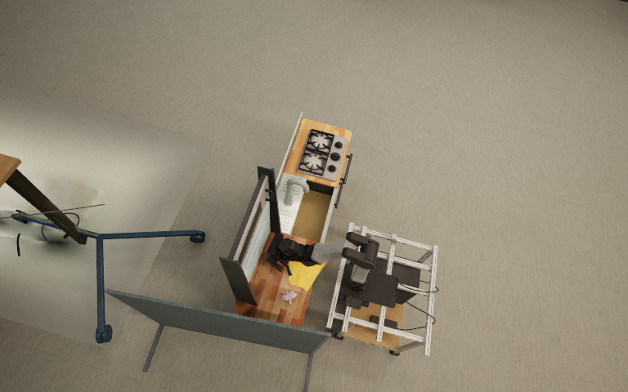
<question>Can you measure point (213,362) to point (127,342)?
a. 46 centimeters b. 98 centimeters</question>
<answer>a.</answer>
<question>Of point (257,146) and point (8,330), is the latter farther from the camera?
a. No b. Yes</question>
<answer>a.</answer>
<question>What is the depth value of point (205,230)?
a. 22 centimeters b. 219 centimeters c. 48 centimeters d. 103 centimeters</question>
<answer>b.</answer>
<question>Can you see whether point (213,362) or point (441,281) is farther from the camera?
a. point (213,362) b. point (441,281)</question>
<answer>b.</answer>
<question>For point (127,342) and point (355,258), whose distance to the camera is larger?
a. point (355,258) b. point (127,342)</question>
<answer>b.</answer>
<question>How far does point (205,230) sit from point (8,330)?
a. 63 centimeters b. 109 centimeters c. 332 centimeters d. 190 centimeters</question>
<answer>b.</answer>
